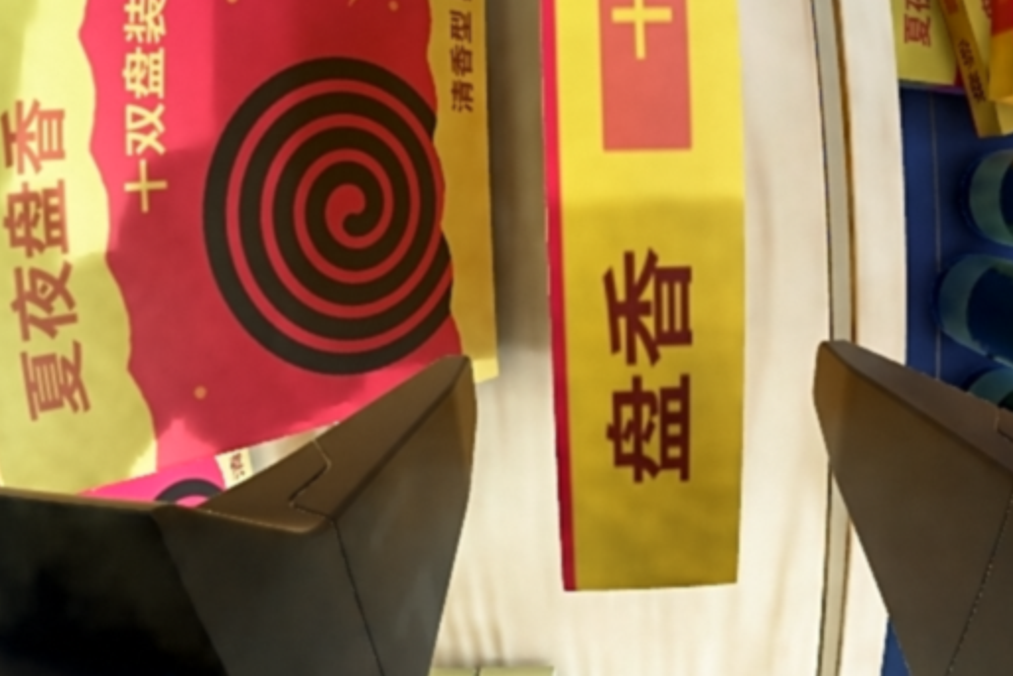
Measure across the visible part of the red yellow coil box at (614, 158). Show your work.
Actual size ≈ 2.3 cm
Opposite edges: (544, 160), (742, 155)
Size in pixels = sqrt((742 - 544)^2 + (160 - 155)^2) = 198 px
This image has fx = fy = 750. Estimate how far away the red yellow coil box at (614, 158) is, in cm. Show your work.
Distance from the camera = focal length * actual size / size in pixels = 750 * 2.3 / 198 = 8.7 cm
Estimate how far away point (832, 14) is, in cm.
21.2
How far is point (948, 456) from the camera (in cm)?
7.2
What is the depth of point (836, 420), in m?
0.10
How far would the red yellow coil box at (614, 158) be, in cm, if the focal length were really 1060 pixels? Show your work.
Distance from the camera = focal length * actual size / size in pixels = 1060 * 2.3 / 198 = 12.3 cm
